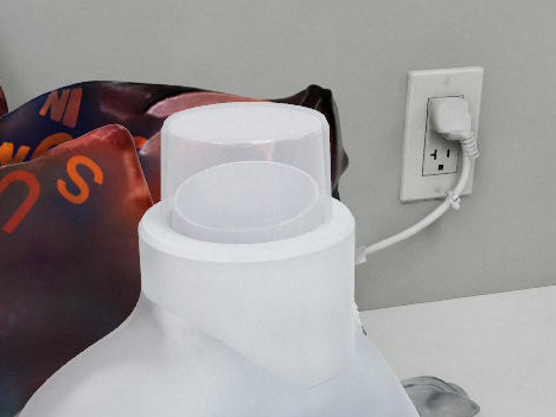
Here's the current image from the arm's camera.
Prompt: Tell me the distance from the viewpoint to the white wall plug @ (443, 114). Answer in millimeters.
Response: Somewhere near 778 millimeters.

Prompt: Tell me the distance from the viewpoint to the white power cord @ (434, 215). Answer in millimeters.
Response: The depth is 790 millimeters.

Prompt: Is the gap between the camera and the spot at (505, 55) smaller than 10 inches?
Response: no

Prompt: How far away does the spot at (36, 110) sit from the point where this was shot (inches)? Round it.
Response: The spot at (36, 110) sits about 21 inches away.

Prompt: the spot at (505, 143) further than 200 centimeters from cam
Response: no

